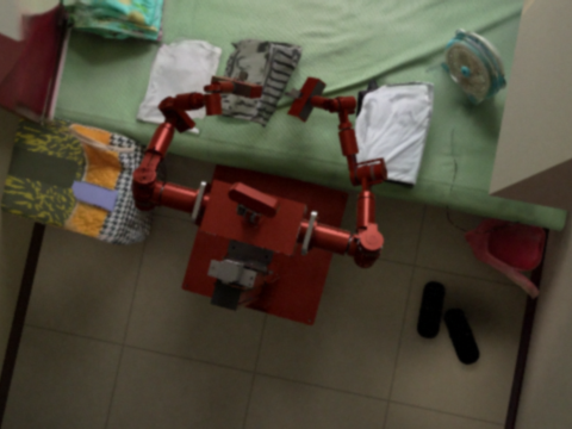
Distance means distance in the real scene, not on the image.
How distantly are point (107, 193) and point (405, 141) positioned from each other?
3.798 ft

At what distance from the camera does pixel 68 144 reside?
2.825m

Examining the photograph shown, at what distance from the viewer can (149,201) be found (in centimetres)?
240.9

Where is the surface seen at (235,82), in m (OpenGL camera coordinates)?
(-0.171, 0.446, -2.461)

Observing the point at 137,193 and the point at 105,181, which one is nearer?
the point at 137,193

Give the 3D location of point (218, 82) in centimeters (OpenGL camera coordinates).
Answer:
(-22.0, 43.0, -237.6)

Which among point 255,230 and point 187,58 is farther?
point 187,58

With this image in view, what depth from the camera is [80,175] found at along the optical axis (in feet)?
9.295

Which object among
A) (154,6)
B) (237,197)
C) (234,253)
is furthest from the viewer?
(154,6)

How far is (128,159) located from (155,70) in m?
0.360

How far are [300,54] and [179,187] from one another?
0.782 metres

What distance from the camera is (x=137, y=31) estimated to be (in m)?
2.793

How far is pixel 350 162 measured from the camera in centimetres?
256.3

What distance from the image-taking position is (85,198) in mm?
2820

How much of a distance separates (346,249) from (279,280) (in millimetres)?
654

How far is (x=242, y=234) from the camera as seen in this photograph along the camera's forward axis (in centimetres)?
229.4

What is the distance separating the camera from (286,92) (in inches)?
110.51

